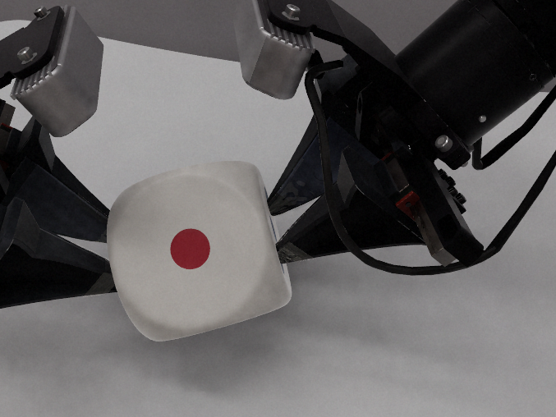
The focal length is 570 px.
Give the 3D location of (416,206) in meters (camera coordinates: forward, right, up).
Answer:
(0.240, 0.059, 0.001)

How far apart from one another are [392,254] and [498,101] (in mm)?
173

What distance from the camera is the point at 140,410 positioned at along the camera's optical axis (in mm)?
343

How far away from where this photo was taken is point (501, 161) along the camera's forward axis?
0.448 m

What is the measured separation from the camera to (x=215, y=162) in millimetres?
298

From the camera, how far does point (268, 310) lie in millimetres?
296

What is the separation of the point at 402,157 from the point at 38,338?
0.866 ft

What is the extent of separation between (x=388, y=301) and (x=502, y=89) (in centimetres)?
17.7

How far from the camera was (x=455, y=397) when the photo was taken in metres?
0.335

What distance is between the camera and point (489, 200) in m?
0.424

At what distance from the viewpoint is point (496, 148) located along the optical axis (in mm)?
289

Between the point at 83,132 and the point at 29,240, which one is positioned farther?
the point at 83,132

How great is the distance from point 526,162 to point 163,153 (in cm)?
29.1

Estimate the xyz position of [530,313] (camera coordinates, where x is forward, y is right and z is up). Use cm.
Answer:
(36.5, 16.4, -6.8)

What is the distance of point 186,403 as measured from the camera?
34.4 cm

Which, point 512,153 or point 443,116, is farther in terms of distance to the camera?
point 512,153

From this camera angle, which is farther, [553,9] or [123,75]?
[123,75]
